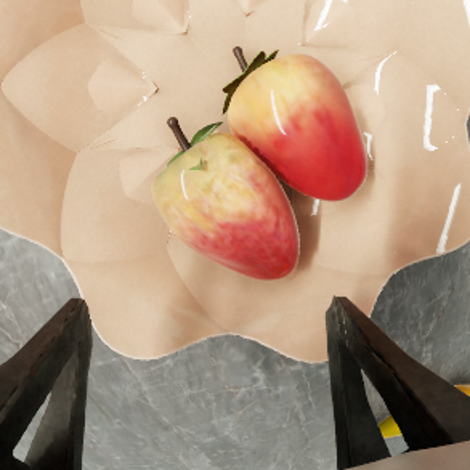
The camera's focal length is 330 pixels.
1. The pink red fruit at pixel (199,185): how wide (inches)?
1.8 inches
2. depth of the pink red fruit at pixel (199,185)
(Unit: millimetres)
120 millimetres
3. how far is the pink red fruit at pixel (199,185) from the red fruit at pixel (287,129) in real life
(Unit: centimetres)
4.1 centimetres
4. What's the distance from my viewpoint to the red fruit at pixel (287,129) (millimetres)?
122 millimetres
